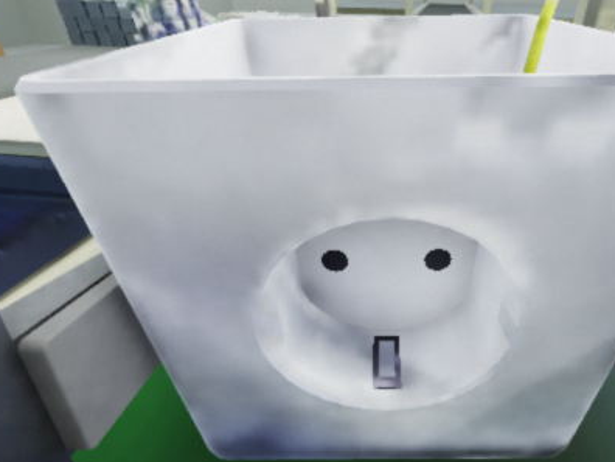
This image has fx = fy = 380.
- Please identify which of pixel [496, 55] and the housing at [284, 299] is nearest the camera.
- That's the housing at [284, 299].
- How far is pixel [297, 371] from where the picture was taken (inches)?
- About 2.5 in from the camera.
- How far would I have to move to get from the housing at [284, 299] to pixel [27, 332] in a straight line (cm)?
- Around 3.1 cm, point to point.
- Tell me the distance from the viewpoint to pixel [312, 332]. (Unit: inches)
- Somewhere near 2.8 in.
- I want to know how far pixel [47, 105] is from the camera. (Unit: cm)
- Roughly 4.3 cm from the viewpoint.
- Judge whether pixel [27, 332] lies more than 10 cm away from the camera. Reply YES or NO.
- NO
